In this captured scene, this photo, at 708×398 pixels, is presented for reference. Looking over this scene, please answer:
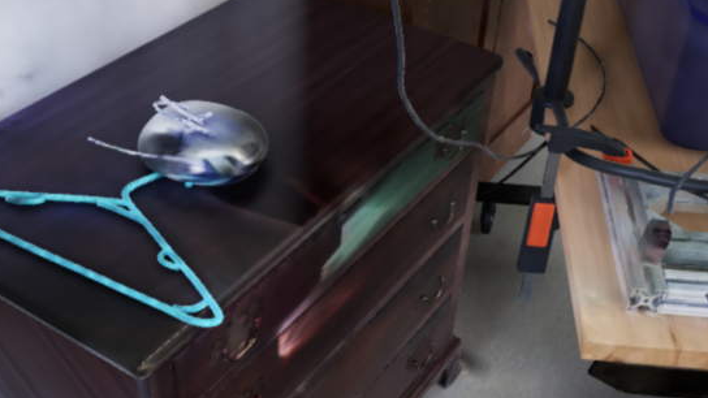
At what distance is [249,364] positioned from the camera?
1.21 meters

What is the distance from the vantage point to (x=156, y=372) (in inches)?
40.57

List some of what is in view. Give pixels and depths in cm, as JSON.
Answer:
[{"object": "blue clothes hanger", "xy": [175, 312], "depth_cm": 103.8}, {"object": "shiny silver disc", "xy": [185, 154], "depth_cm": 121.7}]

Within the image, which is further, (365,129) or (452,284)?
(452,284)

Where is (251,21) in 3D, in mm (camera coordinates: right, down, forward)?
(-173, -300, 1622)

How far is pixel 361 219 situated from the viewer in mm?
1340

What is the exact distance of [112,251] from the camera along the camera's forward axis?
1.13 meters

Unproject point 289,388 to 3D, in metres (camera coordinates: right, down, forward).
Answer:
(-0.091, 0.268, 1.346)

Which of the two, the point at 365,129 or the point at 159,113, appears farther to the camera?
the point at 365,129

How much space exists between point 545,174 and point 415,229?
320 millimetres

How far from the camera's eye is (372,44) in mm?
1577

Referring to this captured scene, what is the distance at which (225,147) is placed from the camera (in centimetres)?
122.1

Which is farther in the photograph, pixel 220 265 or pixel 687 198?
pixel 687 198

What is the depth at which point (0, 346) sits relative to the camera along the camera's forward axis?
119.1 centimetres

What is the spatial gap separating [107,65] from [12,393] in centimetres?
52.2

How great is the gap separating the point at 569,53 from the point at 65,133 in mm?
718

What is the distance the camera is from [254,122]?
1276 millimetres

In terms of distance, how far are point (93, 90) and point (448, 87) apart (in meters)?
0.54
